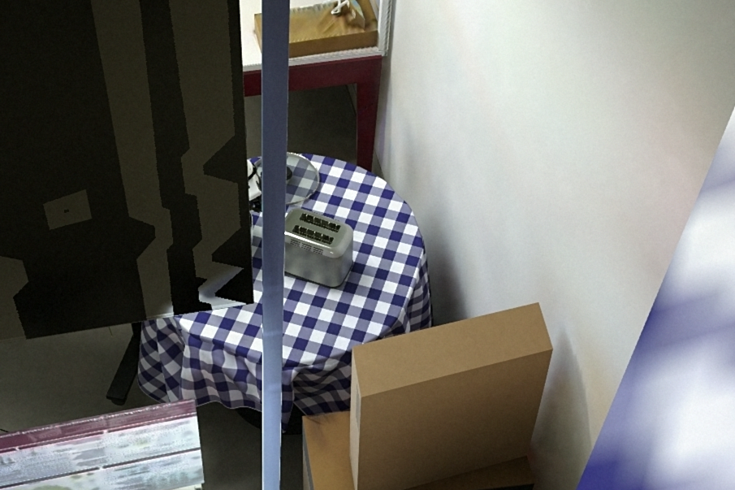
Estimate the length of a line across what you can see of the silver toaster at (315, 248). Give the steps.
Physical span ≈ 22.6 cm
Opposite edges: (305, 280), (327, 216)
Span in pixels = sqrt((327 - 305)^2 + (280 - 216)^2) = 68 px
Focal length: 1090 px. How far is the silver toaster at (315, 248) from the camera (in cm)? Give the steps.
Distance from the camera = focal length * physical span / span in pixels = 1090 * 22.6 / 68 = 362.3 cm
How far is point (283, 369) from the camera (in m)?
3.36
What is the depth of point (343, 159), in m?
5.04
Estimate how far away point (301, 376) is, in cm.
345.2
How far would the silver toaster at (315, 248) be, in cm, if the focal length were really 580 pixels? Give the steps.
Distance from the camera = focal length * physical span / span in pixels = 580 * 22.6 / 68 = 192.8 cm
